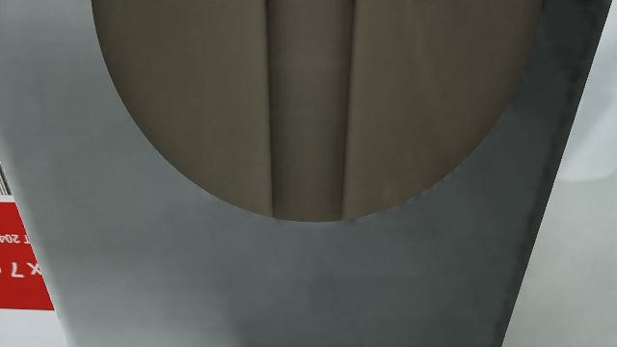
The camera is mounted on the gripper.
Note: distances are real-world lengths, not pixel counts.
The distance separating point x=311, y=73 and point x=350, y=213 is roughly 51mm.
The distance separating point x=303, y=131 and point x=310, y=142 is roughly 5mm.
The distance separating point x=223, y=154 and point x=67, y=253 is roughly 43mm.
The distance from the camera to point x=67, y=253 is 19mm.
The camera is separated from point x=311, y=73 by 120mm.
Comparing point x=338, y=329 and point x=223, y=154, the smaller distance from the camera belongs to point x=338, y=329.
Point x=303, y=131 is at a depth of 129mm.
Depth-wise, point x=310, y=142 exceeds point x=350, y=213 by 20mm.
